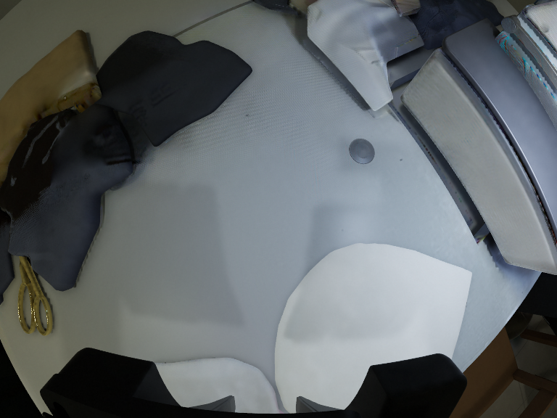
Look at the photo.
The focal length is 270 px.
Is the spot at pixel <195, 385> more remote from the camera than the spot at pixel <477, 58>?
yes

How far away from the viewer does the dark cloth at <66, 162> sit?
Seen from the camera, the dark cloth at <66, 162> lies at a depth of 8.3 inches.

Work out how far the gold handled shears at <35, 316> is from the camera's viewpoint.
The gold handled shears at <35, 316> sit 7.7 inches from the camera.

What's the distance from my viewpoint to the spot at pixel <342, 379>?
The spot at pixel <342, 379> appears at a camera distance of 8.1 inches.

Figure out whether the spot at pixel <555, 309> or the spot at pixel <98, 80> is nearer the camera.
Comparing the spot at pixel <98, 80> and the spot at pixel <555, 309>, the smaller distance from the camera belongs to the spot at pixel <98, 80>.

how much further back is the spot at pixel <478, 390> compared to the spot at pixel <50, 154>
The depth gap between the spot at pixel <50, 154> and the farther spot at pixel <478, 390> is 10.6 inches.

